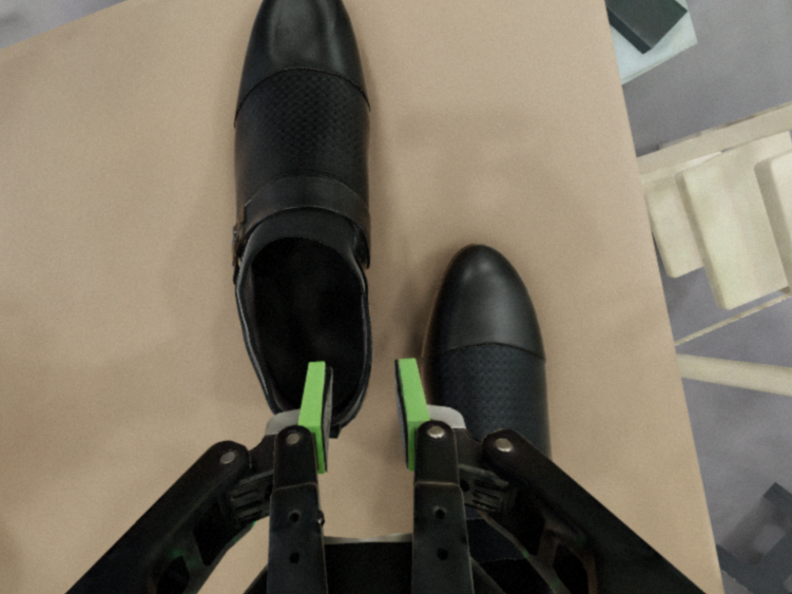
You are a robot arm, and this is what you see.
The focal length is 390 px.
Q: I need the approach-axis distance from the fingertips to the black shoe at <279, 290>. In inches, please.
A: 3.9
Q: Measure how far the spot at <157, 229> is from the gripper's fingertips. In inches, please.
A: 8.1
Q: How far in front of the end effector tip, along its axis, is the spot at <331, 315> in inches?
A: 3.6
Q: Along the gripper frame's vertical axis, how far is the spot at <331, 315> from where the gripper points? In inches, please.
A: 0.7 down
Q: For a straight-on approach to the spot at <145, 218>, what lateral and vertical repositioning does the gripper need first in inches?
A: 6.1 to the left, 1.4 up
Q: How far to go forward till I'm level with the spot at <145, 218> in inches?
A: 5.7
